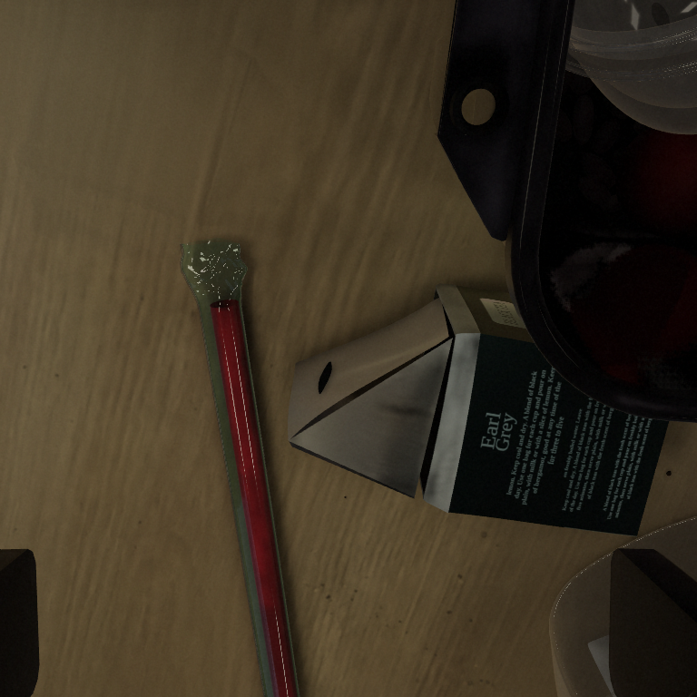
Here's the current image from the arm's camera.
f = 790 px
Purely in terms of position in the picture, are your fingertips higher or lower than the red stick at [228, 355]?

lower

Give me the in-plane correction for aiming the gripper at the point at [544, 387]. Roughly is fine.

right by 3 in, then up by 1 in

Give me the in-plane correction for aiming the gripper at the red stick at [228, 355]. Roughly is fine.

left by 2 in, then up by 1 in

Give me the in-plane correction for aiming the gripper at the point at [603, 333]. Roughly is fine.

right by 3 in, then up by 2 in

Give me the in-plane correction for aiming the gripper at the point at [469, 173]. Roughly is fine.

right by 1 in, then up by 3 in

